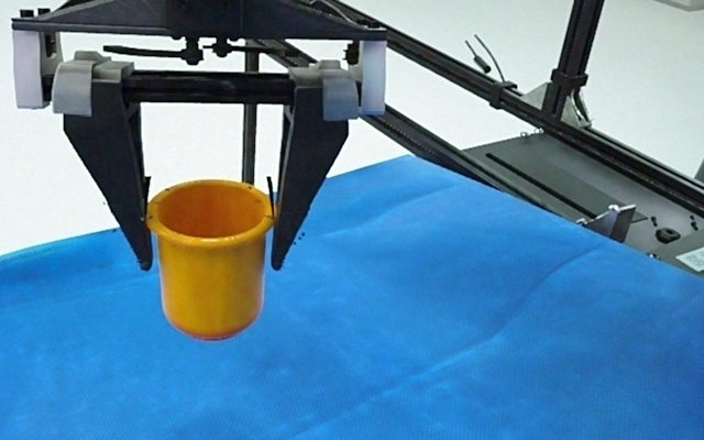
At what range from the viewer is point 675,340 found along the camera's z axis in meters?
0.419

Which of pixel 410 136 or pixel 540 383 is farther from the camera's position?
pixel 410 136

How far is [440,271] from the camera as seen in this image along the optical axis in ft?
1.672

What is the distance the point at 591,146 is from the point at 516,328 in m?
0.308

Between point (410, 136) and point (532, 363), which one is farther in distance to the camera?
point (410, 136)

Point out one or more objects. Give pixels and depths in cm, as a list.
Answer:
- yellow cup [200, 213]: 37.5 cm

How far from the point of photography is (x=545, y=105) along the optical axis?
74.5 centimetres

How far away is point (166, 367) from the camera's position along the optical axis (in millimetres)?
411

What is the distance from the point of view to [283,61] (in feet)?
2.723

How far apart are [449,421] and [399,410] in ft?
0.087

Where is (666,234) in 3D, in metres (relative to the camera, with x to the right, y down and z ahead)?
(0.243, 0.011, 0.582)

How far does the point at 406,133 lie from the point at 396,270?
7.71 inches

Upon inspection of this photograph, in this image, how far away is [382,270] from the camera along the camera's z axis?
0.512m

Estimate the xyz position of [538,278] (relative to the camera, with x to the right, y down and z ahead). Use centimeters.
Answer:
(11.9, 3.8, 48.1)

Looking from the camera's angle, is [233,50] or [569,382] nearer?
[233,50]

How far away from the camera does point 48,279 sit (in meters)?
0.466

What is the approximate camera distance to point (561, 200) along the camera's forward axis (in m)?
0.628
